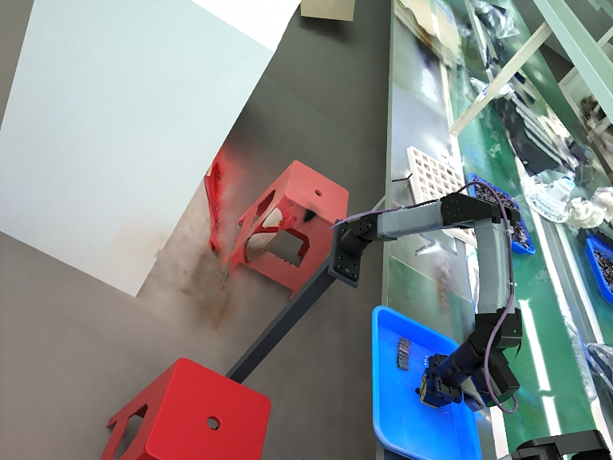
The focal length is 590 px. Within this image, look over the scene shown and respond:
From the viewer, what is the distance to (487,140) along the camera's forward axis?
8.905 feet

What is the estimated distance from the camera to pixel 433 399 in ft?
3.934

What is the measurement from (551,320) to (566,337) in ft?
0.218

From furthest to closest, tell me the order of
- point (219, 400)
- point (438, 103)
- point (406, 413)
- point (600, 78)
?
point (438, 103) > point (600, 78) > point (219, 400) > point (406, 413)

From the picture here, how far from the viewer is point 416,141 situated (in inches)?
88.24

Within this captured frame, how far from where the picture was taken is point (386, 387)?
124.8 cm

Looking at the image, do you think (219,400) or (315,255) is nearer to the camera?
(219,400)

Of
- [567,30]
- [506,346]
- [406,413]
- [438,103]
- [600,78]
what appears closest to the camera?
[506,346]

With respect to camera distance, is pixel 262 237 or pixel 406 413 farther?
pixel 262 237

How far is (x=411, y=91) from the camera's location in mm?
2597

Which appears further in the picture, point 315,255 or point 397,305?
point 315,255

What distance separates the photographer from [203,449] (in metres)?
1.272

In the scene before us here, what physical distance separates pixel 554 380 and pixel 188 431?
1.014 metres

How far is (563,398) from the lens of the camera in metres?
1.602

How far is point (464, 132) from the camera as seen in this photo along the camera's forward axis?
2629 mm

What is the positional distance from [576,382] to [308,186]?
110.7 cm

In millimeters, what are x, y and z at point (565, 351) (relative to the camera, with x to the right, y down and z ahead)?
(786, 369, 1780)

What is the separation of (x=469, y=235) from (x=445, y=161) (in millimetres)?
465

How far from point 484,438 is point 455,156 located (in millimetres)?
1296

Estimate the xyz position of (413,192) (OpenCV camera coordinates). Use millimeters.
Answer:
(351, -122, 1935)

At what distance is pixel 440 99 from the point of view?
2744 mm

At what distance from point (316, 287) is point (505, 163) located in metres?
1.475

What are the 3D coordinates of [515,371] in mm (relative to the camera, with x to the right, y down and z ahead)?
(556, 377, 1562)
